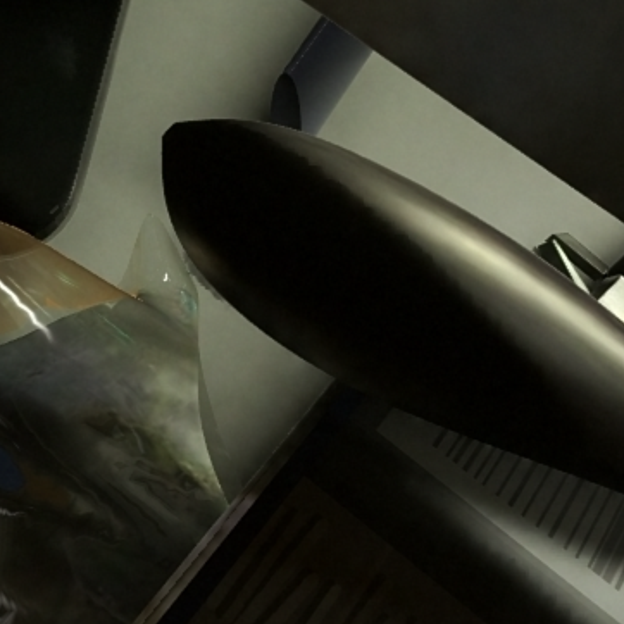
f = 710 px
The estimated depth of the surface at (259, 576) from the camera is 7.8 centimeters.
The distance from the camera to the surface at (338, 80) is 13.1 centimeters.
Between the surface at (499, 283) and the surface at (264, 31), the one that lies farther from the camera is the surface at (264, 31).
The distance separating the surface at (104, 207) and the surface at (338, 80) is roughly 5.0 centimeters.
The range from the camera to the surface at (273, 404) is 12.4 centimeters.
